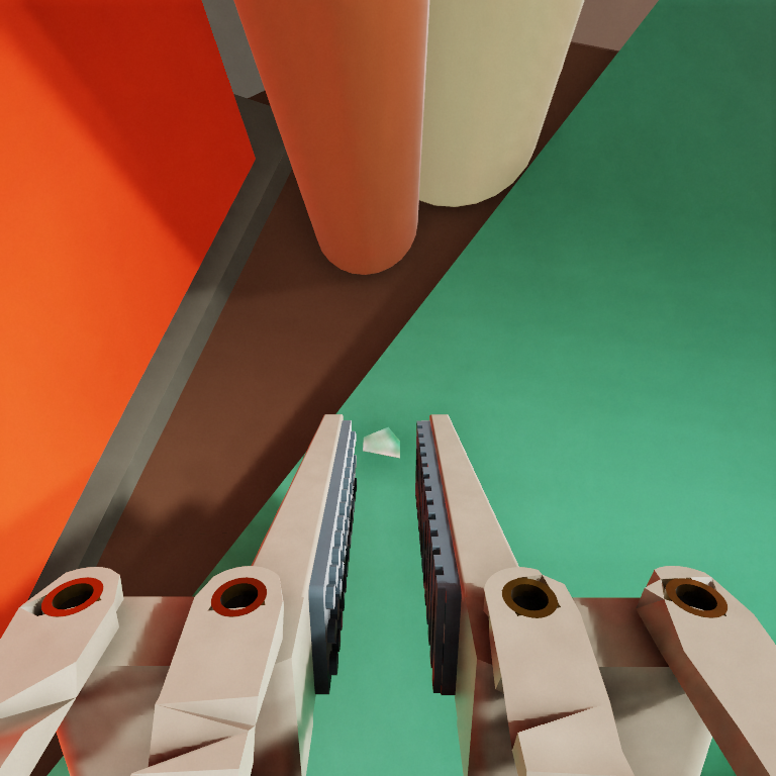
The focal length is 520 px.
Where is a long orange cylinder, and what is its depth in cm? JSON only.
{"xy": [341, 144], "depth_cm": 11.9}
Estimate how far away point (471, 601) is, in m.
0.06
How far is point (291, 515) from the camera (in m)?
0.08
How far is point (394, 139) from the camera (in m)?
0.12
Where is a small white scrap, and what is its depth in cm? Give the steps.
Location: (378, 446)
Edge pixels: (363, 440), (399, 443)
Apparent size = √((399 − 363)² + (443 − 440)²) = 36 px
True size ≈ 1.0 cm
Depth = focal length × true size / apparent size = 520 × 1.0 / 36 = 14.4 cm
